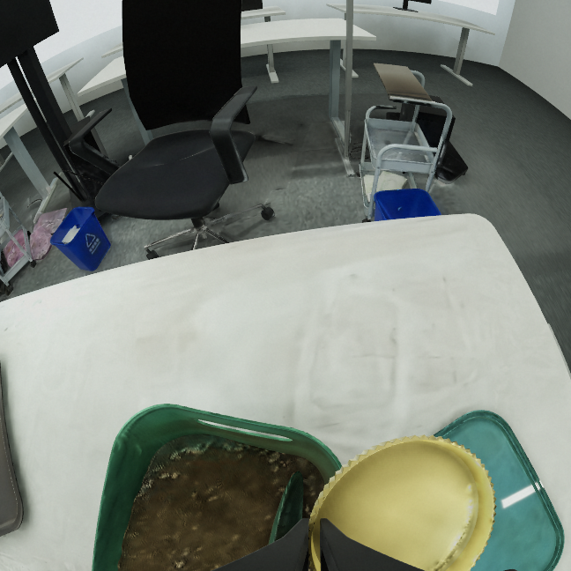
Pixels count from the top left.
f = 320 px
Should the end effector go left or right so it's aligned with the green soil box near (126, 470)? Should be left.
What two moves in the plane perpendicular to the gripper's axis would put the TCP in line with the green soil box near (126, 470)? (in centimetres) Go 14.2 centimetres left and 2.1 centimetres down.
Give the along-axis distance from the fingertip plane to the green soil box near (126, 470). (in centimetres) Approximately 7.8 centimetres.
